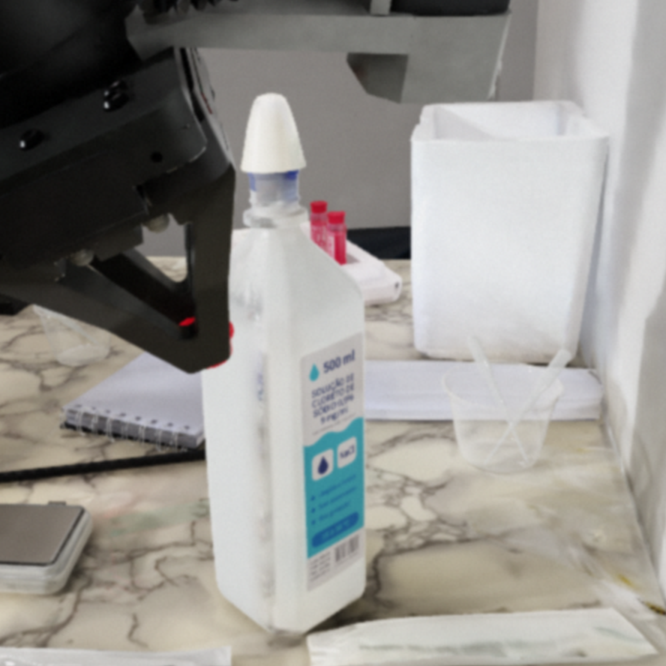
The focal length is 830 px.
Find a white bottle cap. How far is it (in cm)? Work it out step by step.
Pixel: (269, 126)
Opposite edges: (273, 93), (273, 172)
Size in pixels = 172 − 93 = 79 px
True size ≈ 3.1 cm
Depth = focal length × true size ÷ size in pixels = 830 × 3.1 ÷ 79 = 32.6 cm
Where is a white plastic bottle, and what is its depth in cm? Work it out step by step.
Pixel: (297, 531)
Opposite edges: (281, 172), (285, 635)
Size in pixels = √((285 − 281)² + (635 − 172)²) = 463 px
True size ≈ 20.5 cm
Depth = focal length × true size ÷ size in pixels = 830 × 20.5 ÷ 463 = 36.7 cm
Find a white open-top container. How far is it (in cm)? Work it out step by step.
Pixel: (507, 246)
Opposite edges: (411, 231), (595, 231)
Size in pixels = 595 − 411 = 184 px
True size ≈ 12.9 cm
Depth = focal length × true size ÷ size in pixels = 830 × 12.9 ÷ 184 = 58.2 cm
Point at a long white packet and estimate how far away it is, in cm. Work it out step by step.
Pixel: (483, 633)
Opposite edges: (309, 650), (638, 632)
Size in pixels = √((638 − 309)² + (650 − 632)²) = 329 px
True size ≈ 14.4 cm
Depth = focal length × true size ÷ size in pixels = 830 × 14.4 ÷ 329 = 36.3 cm
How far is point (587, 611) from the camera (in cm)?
37.6
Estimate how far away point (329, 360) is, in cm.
33.7
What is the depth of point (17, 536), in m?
0.439
